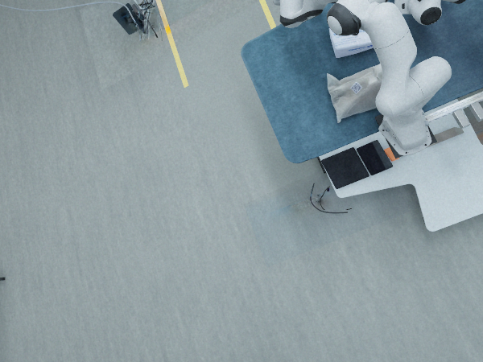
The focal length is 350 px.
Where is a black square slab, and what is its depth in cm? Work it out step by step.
Location: (342, 166)
Opposite edges: (328, 175), (361, 161)
Size in the image = √((361 - 328)² + (175 - 161)²) = 36 px
Actual size ≈ 20.1 cm
Depth = focal length × actual size / size in the image = 350 × 20.1 / 36 = 195.4 cm
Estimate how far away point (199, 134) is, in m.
2.65
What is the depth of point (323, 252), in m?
2.23
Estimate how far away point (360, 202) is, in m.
2.21
